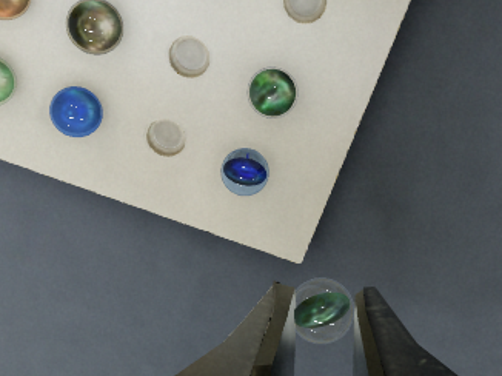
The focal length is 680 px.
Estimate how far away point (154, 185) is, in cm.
19.8
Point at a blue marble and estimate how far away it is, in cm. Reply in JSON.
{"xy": [76, 111], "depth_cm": 17.9}
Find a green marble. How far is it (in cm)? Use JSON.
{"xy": [314, 319], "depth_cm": 14.2}
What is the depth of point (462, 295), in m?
0.219
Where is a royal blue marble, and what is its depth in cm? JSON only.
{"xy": [254, 170], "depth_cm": 18.5}
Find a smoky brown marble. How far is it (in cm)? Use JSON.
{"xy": [96, 31], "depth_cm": 16.9}
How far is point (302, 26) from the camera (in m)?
0.177
